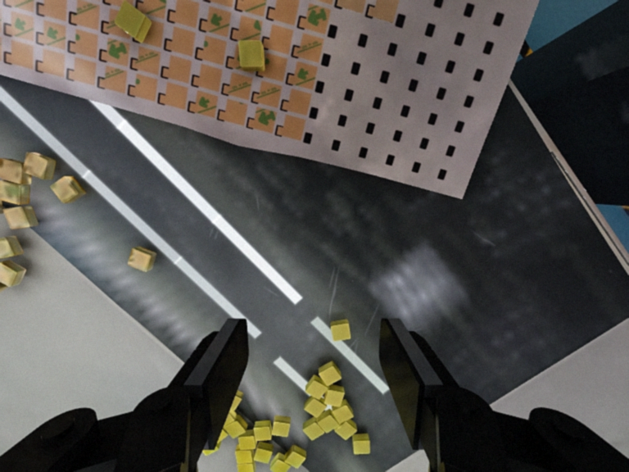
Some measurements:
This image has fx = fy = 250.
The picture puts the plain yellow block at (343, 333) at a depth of 5.6 inches.
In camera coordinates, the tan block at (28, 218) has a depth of 5.1 inches.
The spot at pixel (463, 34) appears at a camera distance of 4.5 inches.
